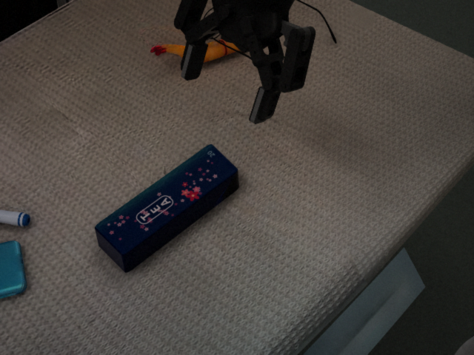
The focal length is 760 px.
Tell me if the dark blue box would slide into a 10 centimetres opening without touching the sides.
Yep
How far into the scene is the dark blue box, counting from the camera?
About 81.9 centimetres
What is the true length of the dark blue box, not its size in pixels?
About 17.3 centimetres
